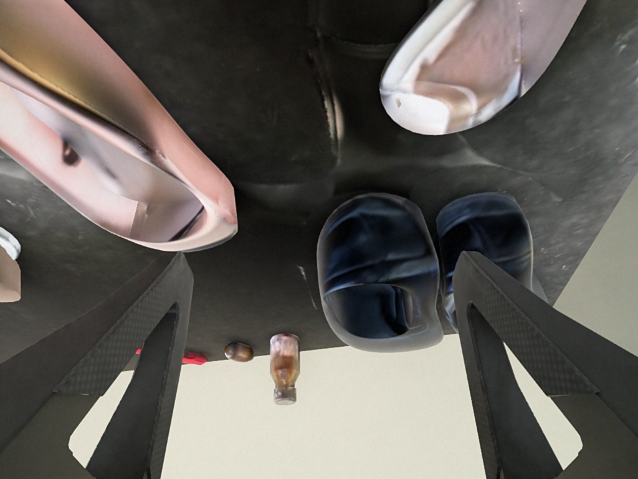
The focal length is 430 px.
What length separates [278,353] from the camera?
513 millimetres

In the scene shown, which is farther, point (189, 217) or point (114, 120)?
point (189, 217)

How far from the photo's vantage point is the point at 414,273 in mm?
293

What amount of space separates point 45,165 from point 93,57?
2.91 inches

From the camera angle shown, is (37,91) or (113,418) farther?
(37,91)

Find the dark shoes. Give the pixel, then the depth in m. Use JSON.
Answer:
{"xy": [395, 302], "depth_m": 0.407}

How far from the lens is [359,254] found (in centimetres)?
28.4

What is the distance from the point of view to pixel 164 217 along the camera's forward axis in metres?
0.289

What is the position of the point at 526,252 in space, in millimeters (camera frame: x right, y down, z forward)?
(145, 9, 298)

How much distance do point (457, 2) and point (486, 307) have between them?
153 mm

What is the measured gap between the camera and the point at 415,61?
21.8 centimetres

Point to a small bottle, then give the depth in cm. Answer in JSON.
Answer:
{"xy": [290, 372], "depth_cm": 50.3}

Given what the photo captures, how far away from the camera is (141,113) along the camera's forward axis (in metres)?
0.216

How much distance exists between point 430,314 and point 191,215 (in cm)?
20.5

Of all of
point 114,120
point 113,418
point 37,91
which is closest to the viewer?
point 113,418

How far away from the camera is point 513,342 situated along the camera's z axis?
3.53 inches

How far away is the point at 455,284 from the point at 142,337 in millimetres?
85

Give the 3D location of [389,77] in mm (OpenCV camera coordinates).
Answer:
(37, -84, 223)

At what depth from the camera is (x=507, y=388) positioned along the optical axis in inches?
4.19
